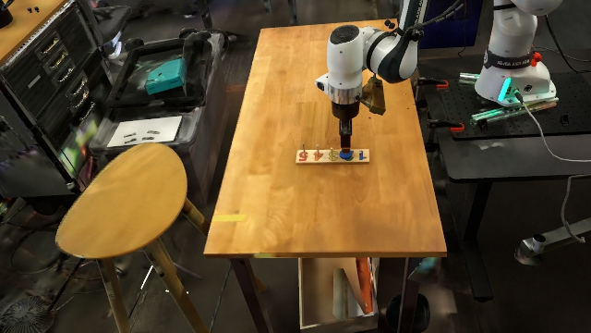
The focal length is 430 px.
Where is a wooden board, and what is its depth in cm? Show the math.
Position in the image: (316, 159)
Endpoints: (296, 154), (369, 154)
Size in the image = 369 - 296 = 73 px
Actual size ≈ 21.6 cm
Distance from the camera = focal length * actual size / size in the image = 430 * 21.6 / 73 = 127.2 cm
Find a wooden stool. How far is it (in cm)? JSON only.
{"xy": [129, 184], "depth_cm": 126.3}
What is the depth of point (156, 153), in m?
1.307
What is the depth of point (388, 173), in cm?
121.3
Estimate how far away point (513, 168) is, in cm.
116.9
